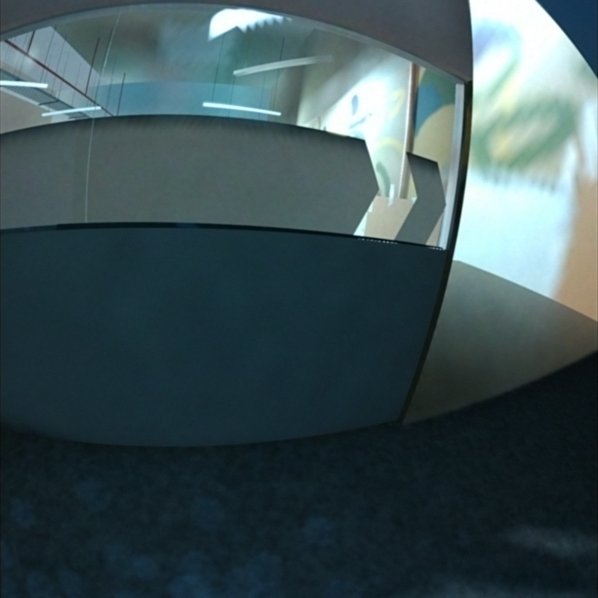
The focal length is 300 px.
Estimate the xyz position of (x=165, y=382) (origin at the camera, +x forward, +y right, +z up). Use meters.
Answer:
(1.199, -0.600, -0.376)

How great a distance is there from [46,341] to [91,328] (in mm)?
262

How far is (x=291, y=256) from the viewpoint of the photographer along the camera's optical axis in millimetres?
1165

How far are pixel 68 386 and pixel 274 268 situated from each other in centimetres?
112.9

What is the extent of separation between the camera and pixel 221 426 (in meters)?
1.37

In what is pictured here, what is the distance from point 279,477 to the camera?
1266 mm

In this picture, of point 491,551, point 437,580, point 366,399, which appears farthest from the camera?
point 366,399

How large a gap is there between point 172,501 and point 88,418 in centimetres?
59.5

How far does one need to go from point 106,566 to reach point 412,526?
1316 millimetres

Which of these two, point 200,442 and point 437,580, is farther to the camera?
point 200,442

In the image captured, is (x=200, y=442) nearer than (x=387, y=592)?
No

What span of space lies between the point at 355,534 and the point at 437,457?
725mm

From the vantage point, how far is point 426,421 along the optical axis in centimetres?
173.8

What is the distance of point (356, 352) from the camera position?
143.5 centimetres

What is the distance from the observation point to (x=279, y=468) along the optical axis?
132.1cm

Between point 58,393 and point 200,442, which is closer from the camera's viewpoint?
point 58,393

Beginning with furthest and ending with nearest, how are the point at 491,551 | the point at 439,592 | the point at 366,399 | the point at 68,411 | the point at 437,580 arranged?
the point at 366,399, the point at 68,411, the point at 491,551, the point at 437,580, the point at 439,592

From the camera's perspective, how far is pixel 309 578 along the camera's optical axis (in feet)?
2.53

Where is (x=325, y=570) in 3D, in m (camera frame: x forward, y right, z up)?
(0.809, 0.105, -1.060)

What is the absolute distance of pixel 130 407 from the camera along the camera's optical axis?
1.19 m

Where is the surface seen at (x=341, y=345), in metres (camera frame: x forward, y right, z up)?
(1.392, 0.202, -0.224)

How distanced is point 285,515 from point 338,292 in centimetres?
103.2

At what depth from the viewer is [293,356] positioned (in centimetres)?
133.5
